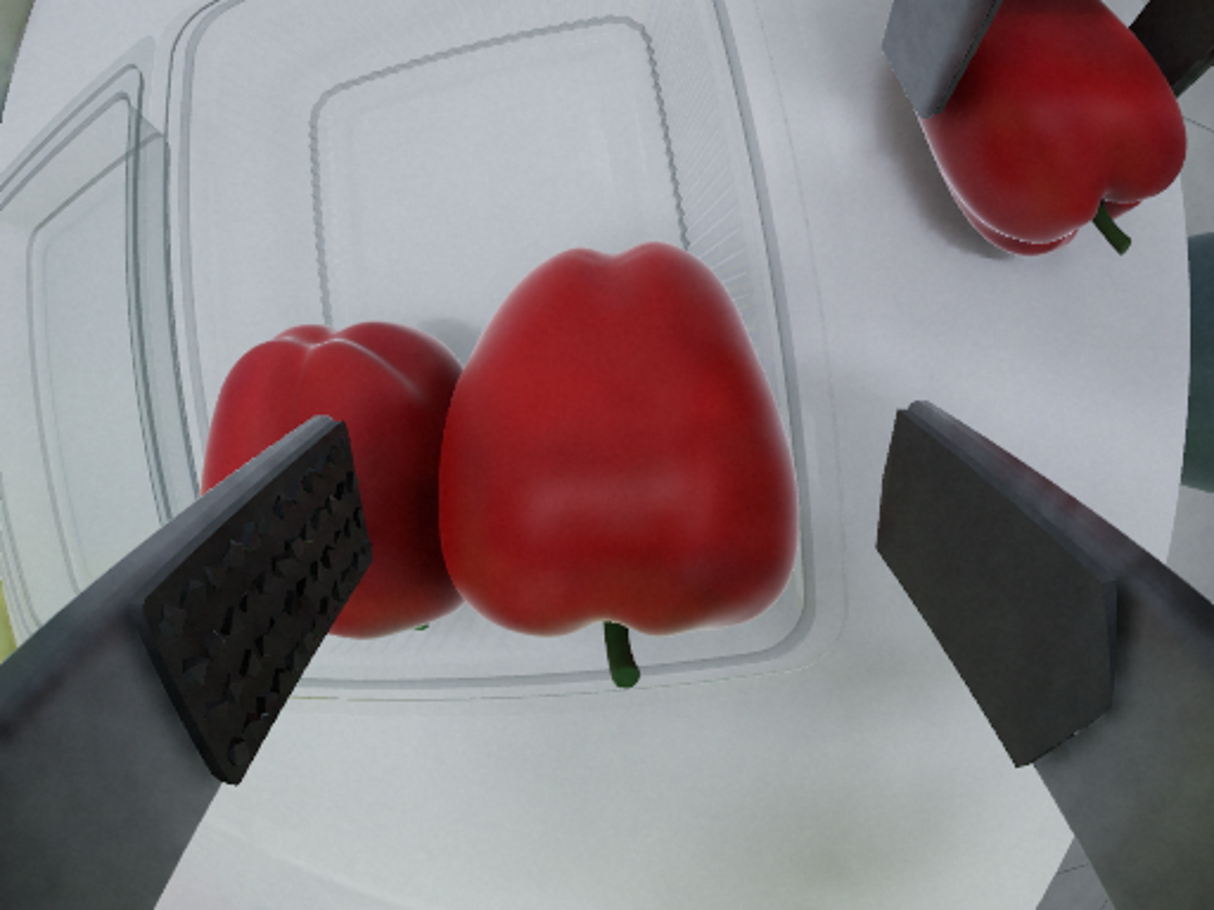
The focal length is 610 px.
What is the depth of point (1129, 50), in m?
0.088
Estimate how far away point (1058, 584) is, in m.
0.046
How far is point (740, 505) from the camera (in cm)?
10.3
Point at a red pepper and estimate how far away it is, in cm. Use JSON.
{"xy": [653, 401], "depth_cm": 10.6}
